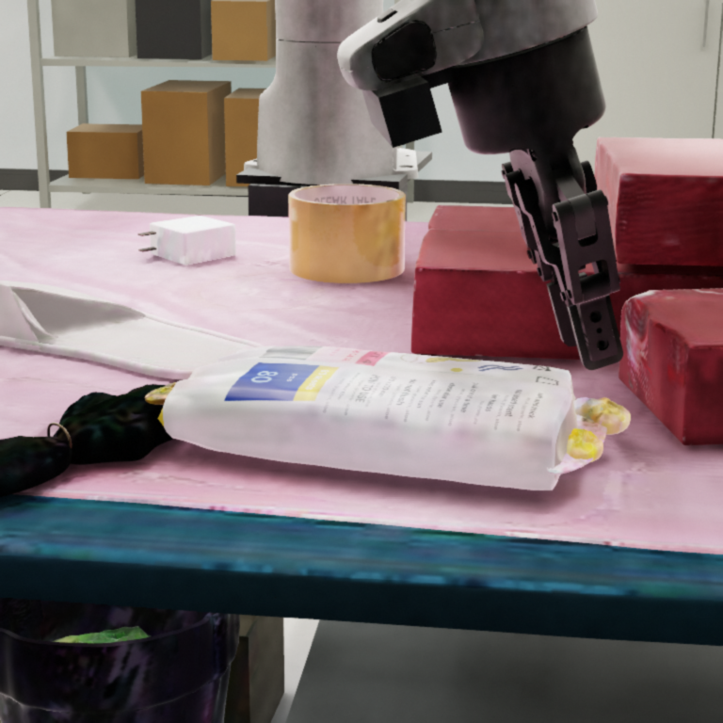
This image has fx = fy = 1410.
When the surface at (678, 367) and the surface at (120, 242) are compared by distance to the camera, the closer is the surface at (678, 367).
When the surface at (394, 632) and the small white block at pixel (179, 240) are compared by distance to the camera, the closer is the small white block at pixel (179, 240).
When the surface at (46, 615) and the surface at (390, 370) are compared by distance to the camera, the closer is the surface at (390, 370).
